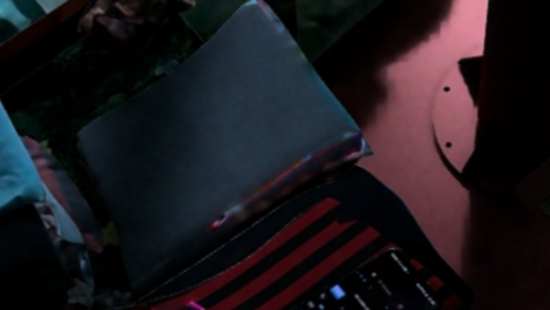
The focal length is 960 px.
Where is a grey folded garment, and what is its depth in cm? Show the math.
Location: (251, 131)
Endpoints: (110, 216), (316, 73)
Apparent span = √((316 − 110)² + (216 − 73)²) = 251 px
Physical span ≈ 25.2 cm
Distance from the camera = focal length × physical span ÷ apparent span = 960 × 25.2 ÷ 251 = 96.4 cm
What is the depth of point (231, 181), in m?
0.94
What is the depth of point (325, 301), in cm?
85.5
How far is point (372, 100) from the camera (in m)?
1.34
